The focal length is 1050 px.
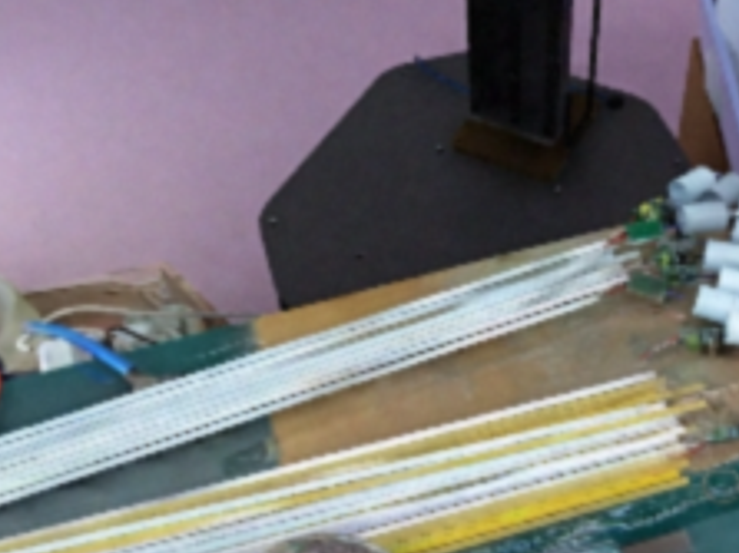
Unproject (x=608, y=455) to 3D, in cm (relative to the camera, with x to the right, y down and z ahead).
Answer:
(19.0, 14.2, 82.0)

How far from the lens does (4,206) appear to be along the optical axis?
85.38 inches

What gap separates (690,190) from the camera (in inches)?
37.65

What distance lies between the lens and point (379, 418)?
879 millimetres

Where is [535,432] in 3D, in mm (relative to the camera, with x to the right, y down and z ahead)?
(135, 125, 841)

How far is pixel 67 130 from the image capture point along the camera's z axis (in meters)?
2.291

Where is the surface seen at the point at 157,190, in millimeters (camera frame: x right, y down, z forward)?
(-395, -171, 2158)

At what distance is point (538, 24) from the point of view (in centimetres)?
140.9

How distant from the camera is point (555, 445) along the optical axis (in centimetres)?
83.2

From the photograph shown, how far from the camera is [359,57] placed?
2362 millimetres

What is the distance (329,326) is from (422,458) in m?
0.162

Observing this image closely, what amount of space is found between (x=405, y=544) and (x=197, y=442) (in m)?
0.194

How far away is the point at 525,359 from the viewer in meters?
0.894

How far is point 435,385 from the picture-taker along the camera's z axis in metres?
0.890
